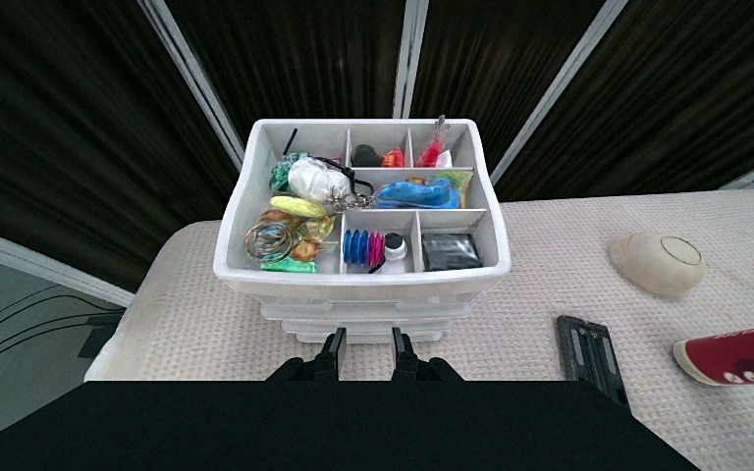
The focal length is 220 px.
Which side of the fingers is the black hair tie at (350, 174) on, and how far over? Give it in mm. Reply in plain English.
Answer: 15 millimeters left to line up with the black hair tie at (350, 174).
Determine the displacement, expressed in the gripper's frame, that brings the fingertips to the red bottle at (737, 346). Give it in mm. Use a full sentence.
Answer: Move the gripper 423 millimeters right, 46 millimeters down and 65 millimeters forward.
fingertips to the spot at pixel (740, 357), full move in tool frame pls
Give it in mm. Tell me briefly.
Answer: Shift 422 millimeters right, 56 millimeters down and 61 millimeters forward.
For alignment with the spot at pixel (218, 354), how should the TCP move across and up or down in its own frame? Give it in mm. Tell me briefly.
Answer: Shift 218 millimeters left and 92 millimeters down.
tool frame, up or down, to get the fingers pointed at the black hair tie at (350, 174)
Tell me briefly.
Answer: Move the gripper up.
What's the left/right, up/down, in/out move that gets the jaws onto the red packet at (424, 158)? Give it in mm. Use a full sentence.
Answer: The fingertips need to go 51 millimeters right, 157 millimeters up and 31 millimeters forward.
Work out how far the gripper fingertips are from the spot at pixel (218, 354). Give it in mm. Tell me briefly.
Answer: It's 266 millimeters.
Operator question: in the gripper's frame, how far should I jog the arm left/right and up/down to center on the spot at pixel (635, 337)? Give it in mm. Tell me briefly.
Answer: Move 389 millimeters right and 75 millimeters down.
